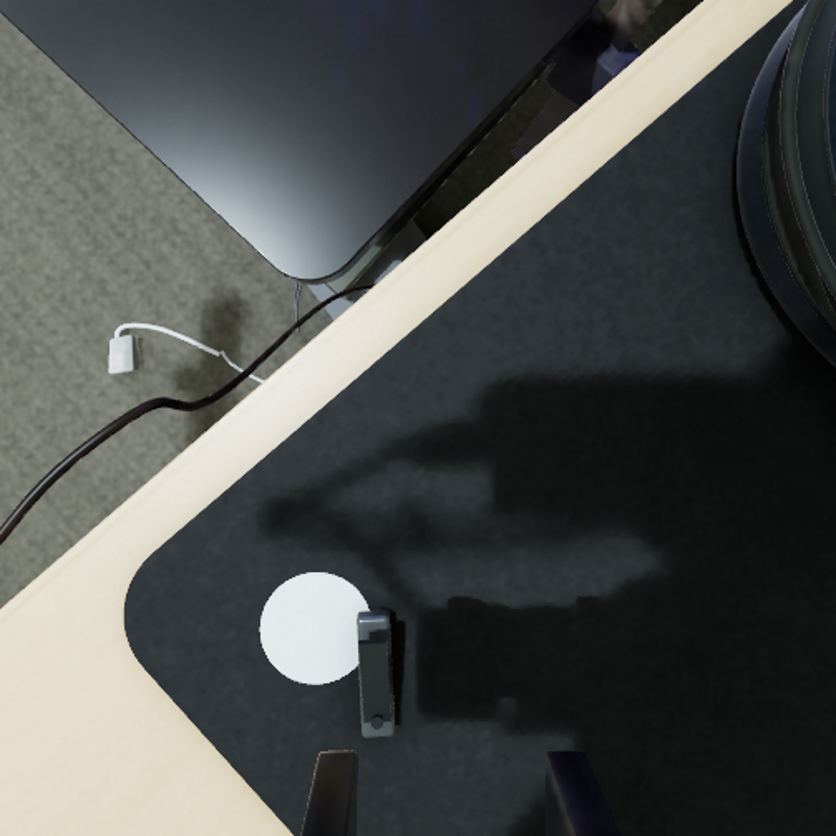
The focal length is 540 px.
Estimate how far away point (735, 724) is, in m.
0.188
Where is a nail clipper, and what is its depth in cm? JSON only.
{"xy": [382, 679], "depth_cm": 17.1}
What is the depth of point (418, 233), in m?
0.941
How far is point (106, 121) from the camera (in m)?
0.925
